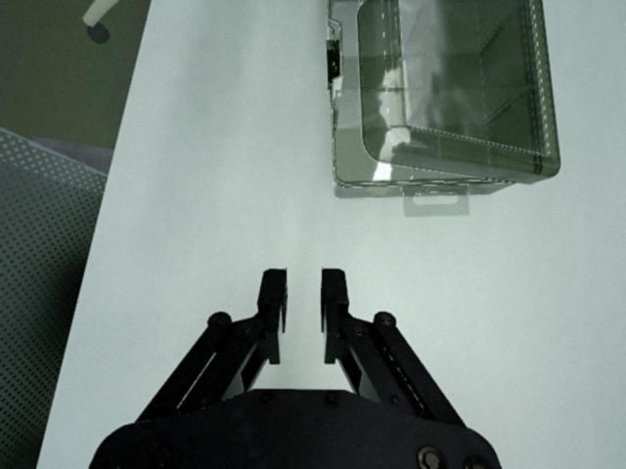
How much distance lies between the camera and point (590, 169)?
22.9 centimetres

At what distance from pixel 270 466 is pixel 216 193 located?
0.602 ft

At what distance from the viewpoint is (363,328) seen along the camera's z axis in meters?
0.10

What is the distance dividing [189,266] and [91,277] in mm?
65

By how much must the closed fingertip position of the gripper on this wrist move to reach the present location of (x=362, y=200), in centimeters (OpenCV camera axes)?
(3.7, -4.0, 9.2)

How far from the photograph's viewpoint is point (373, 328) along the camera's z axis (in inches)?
4.29

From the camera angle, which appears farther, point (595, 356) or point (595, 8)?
point (595, 8)

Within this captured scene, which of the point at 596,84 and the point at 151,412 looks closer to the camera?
the point at 151,412

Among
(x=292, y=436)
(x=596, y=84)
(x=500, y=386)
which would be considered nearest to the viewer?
(x=292, y=436)

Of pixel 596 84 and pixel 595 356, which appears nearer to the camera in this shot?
pixel 595 356

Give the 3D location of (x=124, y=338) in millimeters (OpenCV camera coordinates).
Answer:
(-123, 68, 219)

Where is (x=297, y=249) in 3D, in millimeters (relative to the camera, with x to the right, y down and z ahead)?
(-10, 10, 224)

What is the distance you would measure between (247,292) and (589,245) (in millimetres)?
228

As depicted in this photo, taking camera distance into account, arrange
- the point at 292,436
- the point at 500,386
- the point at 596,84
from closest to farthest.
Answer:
the point at 292,436
the point at 500,386
the point at 596,84

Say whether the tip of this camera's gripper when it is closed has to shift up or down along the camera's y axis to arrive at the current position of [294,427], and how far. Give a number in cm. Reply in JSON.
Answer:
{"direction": "down", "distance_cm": 2.9}

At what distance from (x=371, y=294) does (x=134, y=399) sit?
0.17 metres

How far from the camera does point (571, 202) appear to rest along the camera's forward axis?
0.744ft

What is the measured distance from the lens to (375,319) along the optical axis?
0.356 ft

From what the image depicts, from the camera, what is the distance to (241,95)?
23.7 centimetres

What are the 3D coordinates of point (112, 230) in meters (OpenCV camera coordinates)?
(-0.135, -0.003, 0.227)

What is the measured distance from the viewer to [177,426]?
0.08 meters

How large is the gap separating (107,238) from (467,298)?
0.24 meters

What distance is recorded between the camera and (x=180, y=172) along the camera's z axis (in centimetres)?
23.1

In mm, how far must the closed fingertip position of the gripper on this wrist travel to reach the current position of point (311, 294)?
88

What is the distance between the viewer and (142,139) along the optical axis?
0.23 meters

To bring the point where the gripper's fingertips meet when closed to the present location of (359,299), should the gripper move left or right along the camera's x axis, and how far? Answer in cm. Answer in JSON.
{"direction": "right", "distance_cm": 3.4}

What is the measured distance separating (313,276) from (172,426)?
0.15m
